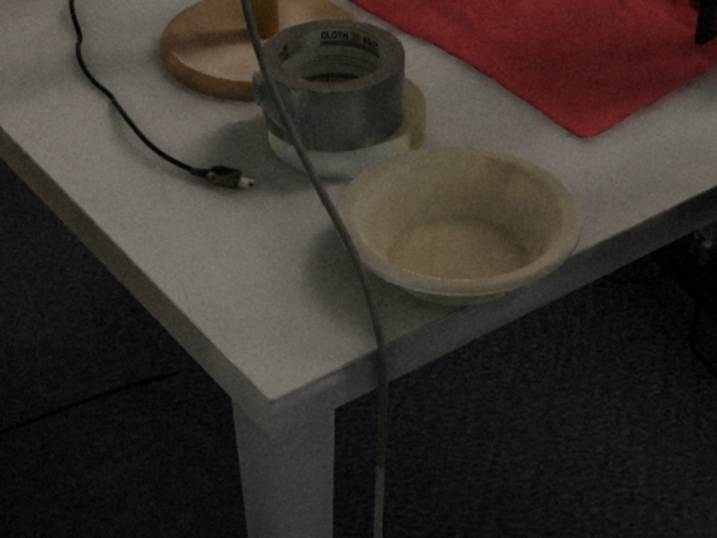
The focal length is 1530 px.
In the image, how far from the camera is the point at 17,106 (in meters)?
1.166

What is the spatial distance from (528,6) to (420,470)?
0.767 meters

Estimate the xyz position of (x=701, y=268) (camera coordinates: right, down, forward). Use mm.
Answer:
(454, -1, 2032)

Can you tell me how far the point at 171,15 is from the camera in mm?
1276

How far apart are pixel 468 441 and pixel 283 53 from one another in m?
0.924

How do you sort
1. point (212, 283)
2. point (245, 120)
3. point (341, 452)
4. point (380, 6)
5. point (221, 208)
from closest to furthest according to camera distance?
1. point (212, 283)
2. point (221, 208)
3. point (245, 120)
4. point (380, 6)
5. point (341, 452)

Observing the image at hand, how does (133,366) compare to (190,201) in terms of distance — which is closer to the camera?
(190,201)

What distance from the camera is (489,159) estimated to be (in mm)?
1036

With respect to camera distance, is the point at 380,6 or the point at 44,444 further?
the point at 44,444

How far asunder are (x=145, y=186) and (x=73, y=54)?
0.658 ft

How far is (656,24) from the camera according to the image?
49.12 inches

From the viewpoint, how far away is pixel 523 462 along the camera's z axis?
189.0cm

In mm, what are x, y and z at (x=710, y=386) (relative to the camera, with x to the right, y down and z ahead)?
(457, 152, 1996)

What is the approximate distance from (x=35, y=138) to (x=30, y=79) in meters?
0.085

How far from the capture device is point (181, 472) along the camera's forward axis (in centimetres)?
188.0

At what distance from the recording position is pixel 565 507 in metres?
1.830

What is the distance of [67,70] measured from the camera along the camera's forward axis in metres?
1.207
